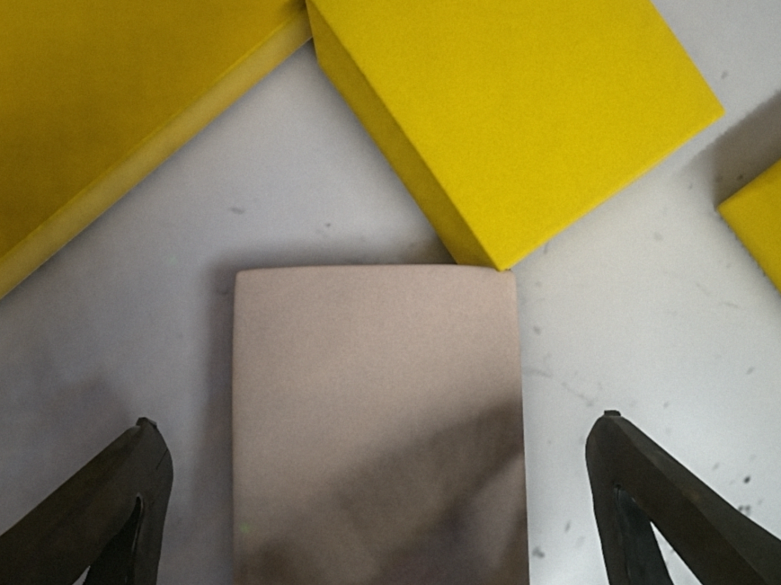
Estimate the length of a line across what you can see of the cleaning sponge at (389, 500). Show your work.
Real size ≈ 6.9 cm
Opposite edges: (232, 502), (526, 499)
Size in the image = √((526 - 232)² + (502 - 499)²) = 294 px
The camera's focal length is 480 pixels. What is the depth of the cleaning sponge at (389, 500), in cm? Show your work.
Depth = focal length · real size / size in the image = 480 · 6.9 / 294 = 11.3 cm
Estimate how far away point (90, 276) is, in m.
0.139
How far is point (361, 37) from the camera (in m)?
0.114
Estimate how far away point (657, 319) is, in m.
0.144
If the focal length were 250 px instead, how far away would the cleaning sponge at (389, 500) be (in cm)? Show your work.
Depth = focal length · real size / size in the image = 250 · 6.9 / 294 = 5.9 cm
